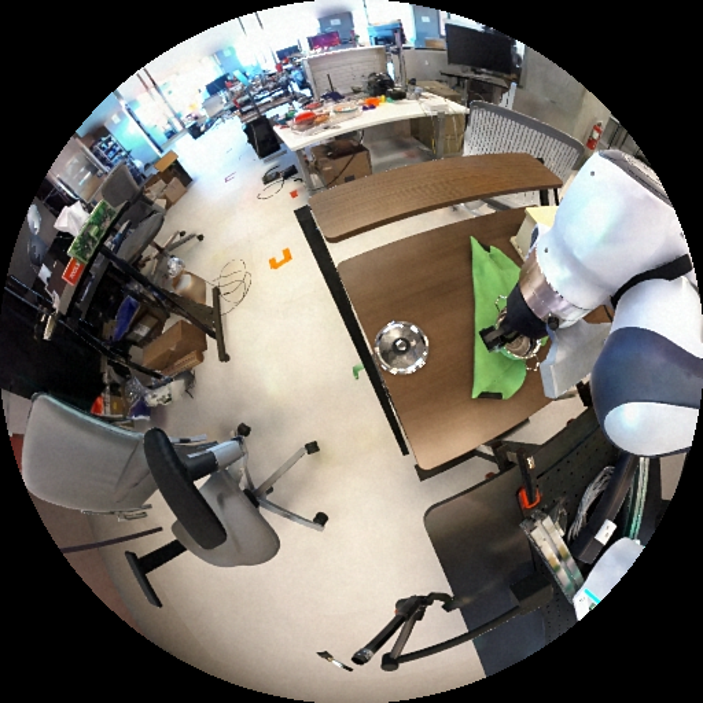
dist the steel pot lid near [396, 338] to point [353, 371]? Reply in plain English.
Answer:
It's about 735 mm.
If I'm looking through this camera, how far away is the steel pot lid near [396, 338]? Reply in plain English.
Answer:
433 mm or so.
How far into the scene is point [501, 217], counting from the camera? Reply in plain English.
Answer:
473 mm, roughly.
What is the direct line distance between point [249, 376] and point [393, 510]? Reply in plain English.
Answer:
1002 mm or so.
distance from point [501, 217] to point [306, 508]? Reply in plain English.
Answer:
1376 mm
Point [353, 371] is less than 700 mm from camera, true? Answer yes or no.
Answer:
no
